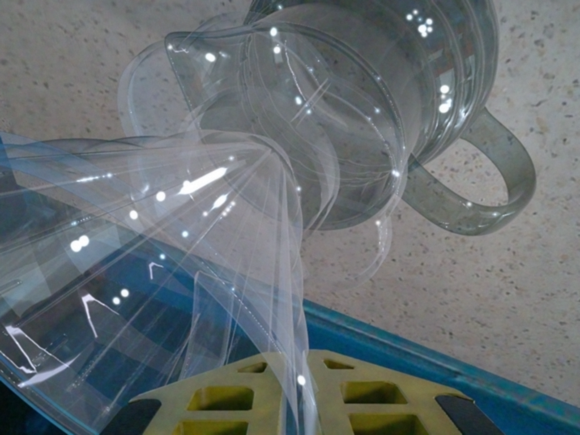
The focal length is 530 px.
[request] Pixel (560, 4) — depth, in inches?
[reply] Depth: 8.0 inches.
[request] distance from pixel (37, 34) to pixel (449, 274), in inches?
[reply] That's roughly 11.5 inches.
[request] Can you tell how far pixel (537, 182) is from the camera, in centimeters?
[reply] Somewhere near 25.0 centimeters.
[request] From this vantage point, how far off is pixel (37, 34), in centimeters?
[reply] Roughly 33.4 centimeters.
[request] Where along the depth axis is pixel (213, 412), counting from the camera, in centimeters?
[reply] Close to 8.2 centimeters.
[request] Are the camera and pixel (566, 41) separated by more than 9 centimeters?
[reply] yes
